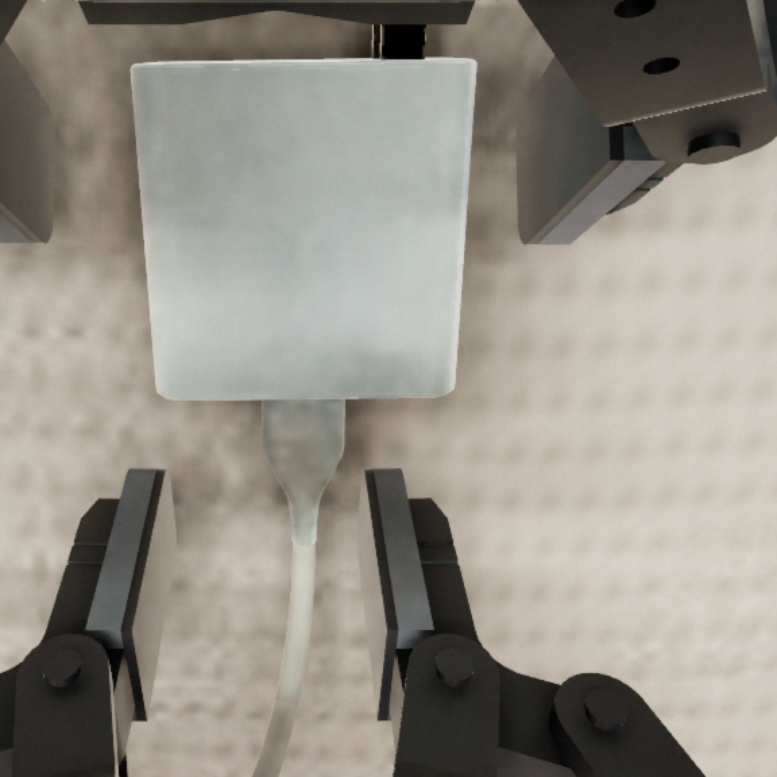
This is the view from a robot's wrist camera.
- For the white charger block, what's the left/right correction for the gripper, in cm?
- 0.3cm to the right
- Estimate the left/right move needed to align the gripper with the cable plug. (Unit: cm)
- 0.8cm to the right
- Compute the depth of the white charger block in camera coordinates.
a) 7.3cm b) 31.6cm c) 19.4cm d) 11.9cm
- d
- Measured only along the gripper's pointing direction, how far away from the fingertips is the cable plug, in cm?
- 0.9cm
